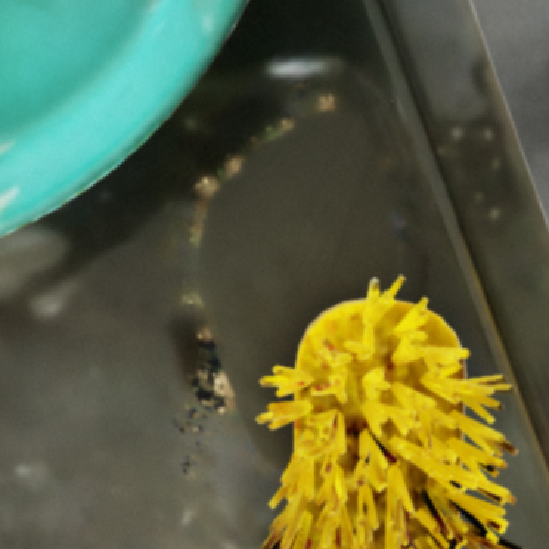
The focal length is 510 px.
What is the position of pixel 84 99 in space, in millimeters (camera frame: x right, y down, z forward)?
(-47, -44, 141)

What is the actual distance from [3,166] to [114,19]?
0.169 ft

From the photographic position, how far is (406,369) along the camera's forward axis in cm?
13.4

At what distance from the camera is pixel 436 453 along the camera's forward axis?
0.112 meters

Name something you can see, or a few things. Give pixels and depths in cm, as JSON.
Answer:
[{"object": "yellow scrub brush", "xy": [349, 458], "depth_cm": 13.6}]

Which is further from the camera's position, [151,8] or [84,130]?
[151,8]

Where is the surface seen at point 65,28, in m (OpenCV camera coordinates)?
(-0.055, -0.065, 0.151)

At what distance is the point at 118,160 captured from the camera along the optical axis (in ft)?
0.370

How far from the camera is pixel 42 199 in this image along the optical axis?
11.4 centimetres

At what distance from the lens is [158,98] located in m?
0.113

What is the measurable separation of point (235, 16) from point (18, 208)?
60 millimetres

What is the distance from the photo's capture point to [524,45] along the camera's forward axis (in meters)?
0.628

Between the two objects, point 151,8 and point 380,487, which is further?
point 151,8

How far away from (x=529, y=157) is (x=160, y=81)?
63.3cm

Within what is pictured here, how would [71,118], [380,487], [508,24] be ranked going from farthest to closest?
[508,24]
[71,118]
[380,487]

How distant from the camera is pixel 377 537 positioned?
13.6 centimetres

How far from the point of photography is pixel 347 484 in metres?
0.136
